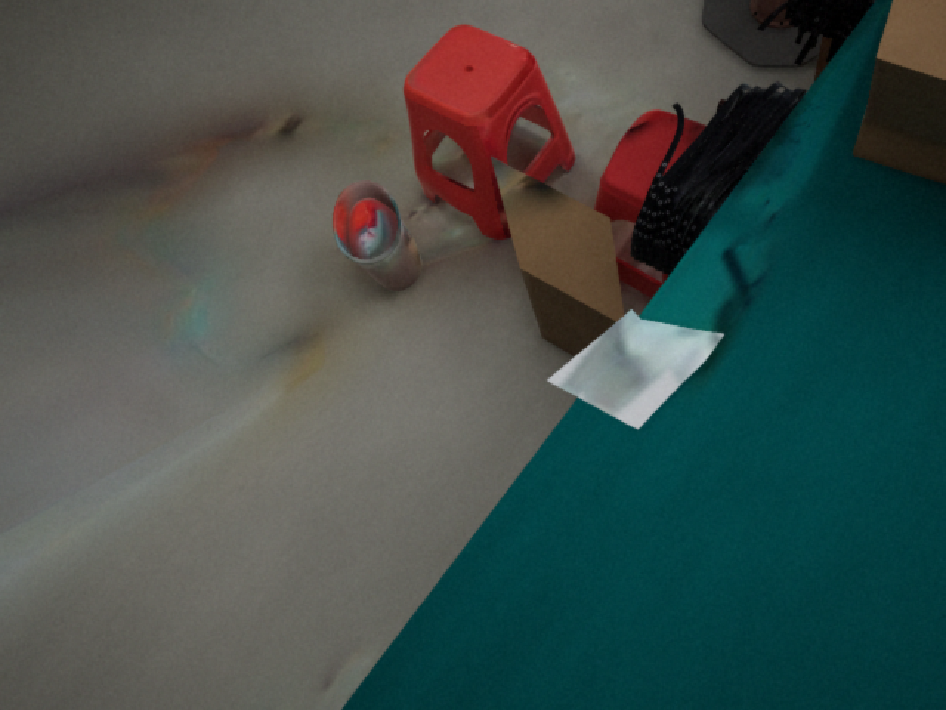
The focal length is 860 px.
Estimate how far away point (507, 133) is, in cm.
251.0
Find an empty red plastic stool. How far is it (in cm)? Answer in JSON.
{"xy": [451, 89], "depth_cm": 246.1}
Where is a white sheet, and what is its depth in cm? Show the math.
Location: (639, 366)
Edges: (608, 330), (671, 393)
Apparent size = √((671 - 608)² + (393 - 330)²) = 89 px
Physical size ≈ 18.9 cm
Depth = focal length × physical size / apparent size = 860 × 18.9 / 89 = 182.6 cm
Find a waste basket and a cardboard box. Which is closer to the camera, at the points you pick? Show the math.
Waste basket: pixel (373, 210), depth ≈ 266.3 cm
Cardboard box: pixel (575, 301), depth ≈ 219.0 cm
Depths: 219.0 < 266.3
Closer: cardboard box
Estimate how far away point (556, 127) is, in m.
2.702
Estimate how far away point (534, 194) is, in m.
2.343
